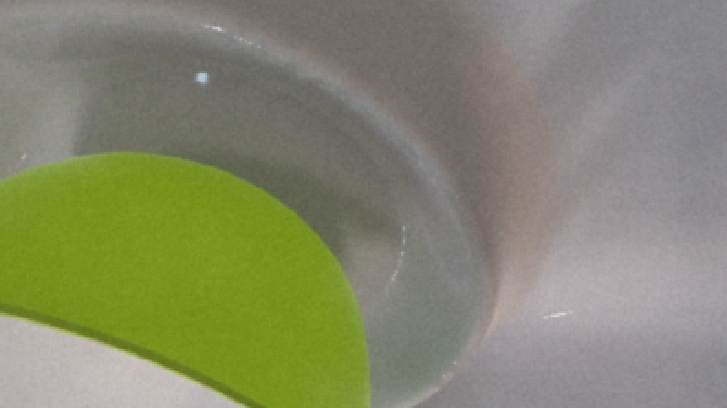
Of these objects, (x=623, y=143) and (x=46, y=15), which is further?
(x=623, y=143)

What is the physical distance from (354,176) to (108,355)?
9.8cm

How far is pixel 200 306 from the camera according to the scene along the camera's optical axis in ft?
0.251

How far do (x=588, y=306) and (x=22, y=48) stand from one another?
0.143m

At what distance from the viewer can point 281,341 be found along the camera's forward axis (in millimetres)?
82

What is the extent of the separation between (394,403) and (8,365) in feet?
0.346

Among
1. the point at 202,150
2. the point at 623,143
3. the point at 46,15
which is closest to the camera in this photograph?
the point at 46,15

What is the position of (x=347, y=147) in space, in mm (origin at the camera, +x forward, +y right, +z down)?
(120, -4, -13)

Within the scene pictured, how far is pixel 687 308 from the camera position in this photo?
12.9cm

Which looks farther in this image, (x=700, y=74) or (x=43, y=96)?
(x=43, y=96)

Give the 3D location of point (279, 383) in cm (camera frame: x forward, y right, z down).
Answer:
(7.7, -1.3, 2.7)

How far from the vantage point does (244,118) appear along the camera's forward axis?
0.120 m

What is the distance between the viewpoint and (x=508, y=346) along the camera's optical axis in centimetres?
15.1

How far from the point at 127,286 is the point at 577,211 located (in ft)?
0.316

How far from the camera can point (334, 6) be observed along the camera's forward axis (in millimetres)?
88

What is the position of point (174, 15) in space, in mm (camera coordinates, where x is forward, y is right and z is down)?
(83, -29, -29)

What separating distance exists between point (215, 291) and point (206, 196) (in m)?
0.023

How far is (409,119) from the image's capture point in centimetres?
8.8

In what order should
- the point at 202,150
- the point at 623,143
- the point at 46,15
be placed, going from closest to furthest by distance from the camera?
the point at 46,15, the point at 623,143, the point at 202,150

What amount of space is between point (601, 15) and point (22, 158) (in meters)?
0.140

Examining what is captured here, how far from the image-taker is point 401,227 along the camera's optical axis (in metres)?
0.132

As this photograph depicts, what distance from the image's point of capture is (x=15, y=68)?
10.9 cm
